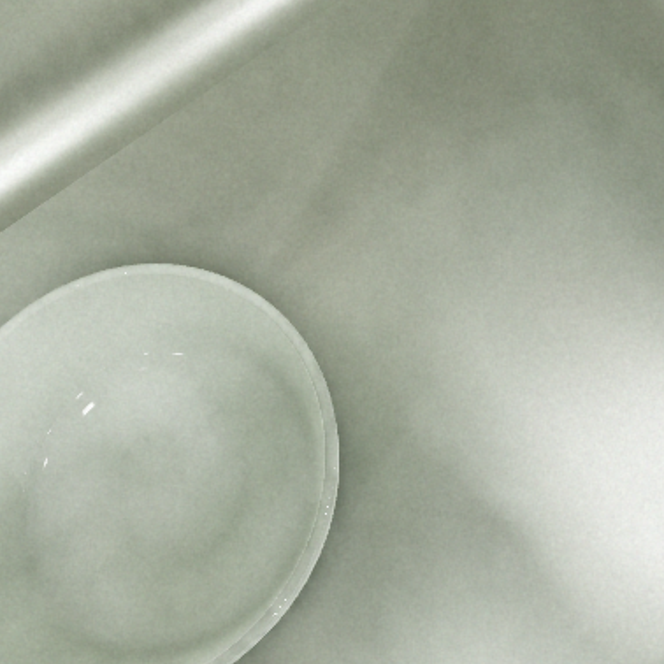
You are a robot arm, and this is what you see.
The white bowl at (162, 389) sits 241 mm from the camera.
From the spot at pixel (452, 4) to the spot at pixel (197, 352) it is 153 mm.
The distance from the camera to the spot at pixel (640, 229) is 238 mm.
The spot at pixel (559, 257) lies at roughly 237 mm from the camera.
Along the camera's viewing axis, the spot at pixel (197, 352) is 238 mm out.
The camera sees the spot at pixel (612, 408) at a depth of 226 mm.
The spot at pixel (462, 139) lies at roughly 246 mm from the camera.
